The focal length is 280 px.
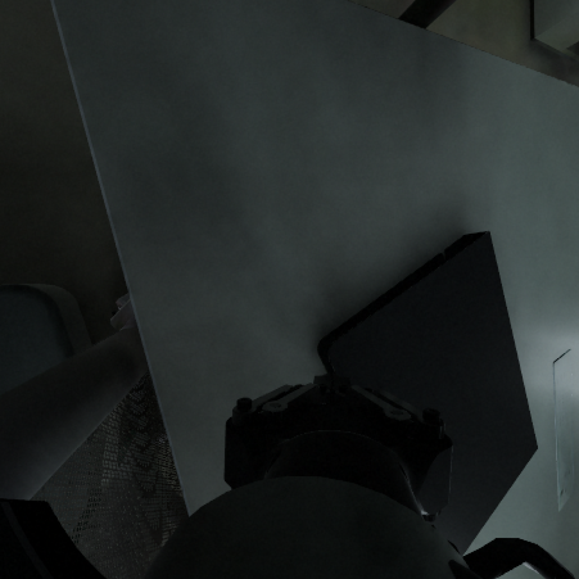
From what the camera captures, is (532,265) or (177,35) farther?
(532,265)

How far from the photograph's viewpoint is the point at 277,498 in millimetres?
40

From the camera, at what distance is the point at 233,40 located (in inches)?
7.76

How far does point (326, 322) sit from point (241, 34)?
8.39 inches

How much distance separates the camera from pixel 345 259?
241 mm

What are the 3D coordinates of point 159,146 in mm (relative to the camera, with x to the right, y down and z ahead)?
(-77, -84, 177)

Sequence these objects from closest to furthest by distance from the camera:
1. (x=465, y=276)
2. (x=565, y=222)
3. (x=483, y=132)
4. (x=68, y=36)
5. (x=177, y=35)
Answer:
(x=68, y=36) < (x=177, y=35) < (x=465, y=276) < (x=483, y=132) < (x=565, y=222)

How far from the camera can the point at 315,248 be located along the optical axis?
0.227 meters

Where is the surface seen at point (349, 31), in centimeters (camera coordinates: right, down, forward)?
(5.2, -21.4, 24.2)

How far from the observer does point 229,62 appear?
0.196 metres

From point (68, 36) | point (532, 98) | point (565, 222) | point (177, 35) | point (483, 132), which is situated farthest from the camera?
point (565, 222)

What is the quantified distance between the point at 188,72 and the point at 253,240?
10.8 cm

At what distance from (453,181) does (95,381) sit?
37.6cm

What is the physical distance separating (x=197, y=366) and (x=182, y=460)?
62 millimetres

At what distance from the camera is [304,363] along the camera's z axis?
223mm

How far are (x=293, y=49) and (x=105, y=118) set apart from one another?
144 mm

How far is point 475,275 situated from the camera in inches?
11.21

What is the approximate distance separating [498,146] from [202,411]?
1.484 feet

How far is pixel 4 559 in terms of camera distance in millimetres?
11

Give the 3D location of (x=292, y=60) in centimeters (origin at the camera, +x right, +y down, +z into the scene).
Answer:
(0.3, -16.9, 21.7)

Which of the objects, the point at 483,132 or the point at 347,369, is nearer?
the point at 347,369

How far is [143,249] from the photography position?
0.564 ft

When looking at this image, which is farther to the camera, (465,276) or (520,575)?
(520,575)
